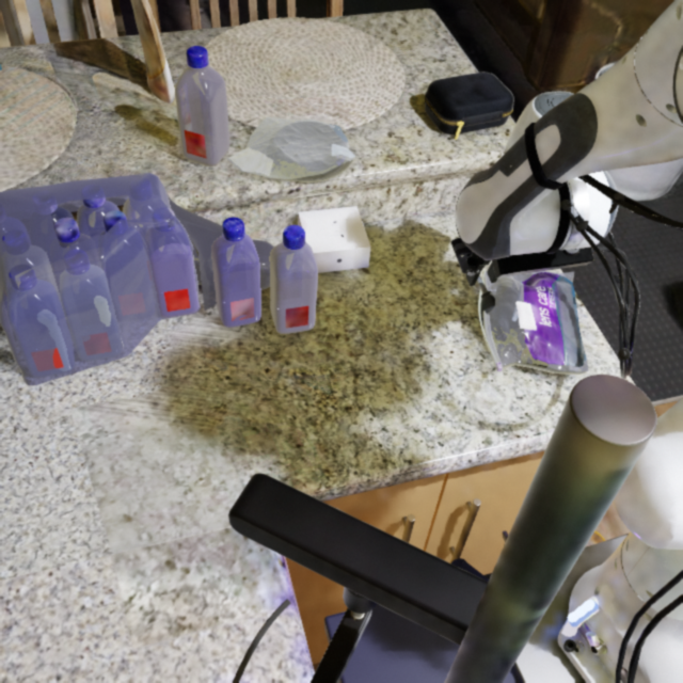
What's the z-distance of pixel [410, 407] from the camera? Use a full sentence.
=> Pixel [410, 407] appears at a camera distance of 1095 millimetres.
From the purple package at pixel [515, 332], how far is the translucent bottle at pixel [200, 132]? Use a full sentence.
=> The purple package at pixel [515, 332] and the translucent bottle at pixel [200, 132] are 555 millimetres apart.
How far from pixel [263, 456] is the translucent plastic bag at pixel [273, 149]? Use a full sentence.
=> Pixel [263, 456] lies at a distance from the translucent plastic bag at pixel [273, 149] of about 485 millimetres.
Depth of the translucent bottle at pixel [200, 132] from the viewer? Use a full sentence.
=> Looking through the camera, the translucent bottle at pixel [200, 132] is about 1178 millimetres away.
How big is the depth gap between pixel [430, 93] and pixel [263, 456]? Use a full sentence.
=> Seen from the camera, pixel [430, 93] lies further off than pixel [263, 456] by about 280 millimetres.
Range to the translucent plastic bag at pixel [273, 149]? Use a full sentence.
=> The range from the camera to the translucent plastic bag at pixel [273, 149] is 1216 millimetres.
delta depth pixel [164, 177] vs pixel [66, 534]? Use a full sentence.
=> Depth-wise, pixel [164, 177] exceeds pixel [66, 534] by 261 millimetres.
